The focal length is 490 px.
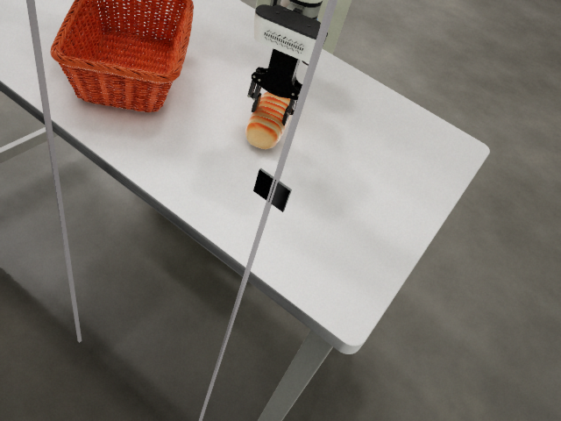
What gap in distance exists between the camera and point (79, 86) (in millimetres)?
766

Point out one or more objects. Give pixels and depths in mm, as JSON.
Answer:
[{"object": "orange basket", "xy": [121, 85], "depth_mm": 762}]

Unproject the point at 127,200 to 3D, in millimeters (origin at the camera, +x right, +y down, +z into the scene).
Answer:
(-515, -34, 1636)

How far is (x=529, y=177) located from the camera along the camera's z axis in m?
2.283

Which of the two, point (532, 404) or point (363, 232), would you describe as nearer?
point (363, 232)

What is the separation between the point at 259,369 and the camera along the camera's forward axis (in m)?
1.353

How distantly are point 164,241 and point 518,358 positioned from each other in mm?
1211

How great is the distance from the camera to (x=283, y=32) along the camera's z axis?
631mm

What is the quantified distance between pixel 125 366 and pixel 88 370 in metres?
0.092

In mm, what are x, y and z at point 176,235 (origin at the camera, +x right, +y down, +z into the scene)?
(-339, 82, 1589)

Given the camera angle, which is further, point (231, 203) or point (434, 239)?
point (434, 239)

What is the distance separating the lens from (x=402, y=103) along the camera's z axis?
1.037m

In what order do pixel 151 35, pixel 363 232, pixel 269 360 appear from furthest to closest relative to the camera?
pixel 269 360
pixel 151 35
pixel 363 232

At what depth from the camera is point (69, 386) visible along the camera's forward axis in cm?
121.0

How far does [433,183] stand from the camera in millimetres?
880

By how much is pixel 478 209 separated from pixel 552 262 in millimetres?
347

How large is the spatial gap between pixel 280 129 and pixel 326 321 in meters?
0.347

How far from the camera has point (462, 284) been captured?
1.740m
